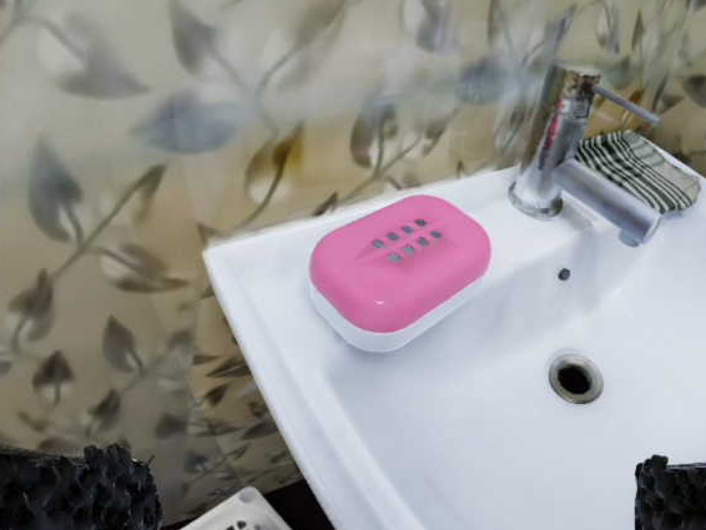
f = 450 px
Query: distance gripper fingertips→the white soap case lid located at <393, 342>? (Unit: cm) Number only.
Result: 18.4
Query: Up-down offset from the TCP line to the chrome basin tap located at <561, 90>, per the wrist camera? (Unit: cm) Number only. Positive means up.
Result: 17.9
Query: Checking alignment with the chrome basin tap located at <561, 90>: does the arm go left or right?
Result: right
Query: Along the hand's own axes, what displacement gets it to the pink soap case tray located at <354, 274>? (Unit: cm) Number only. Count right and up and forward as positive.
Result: -2.5, 4.4, 17.5
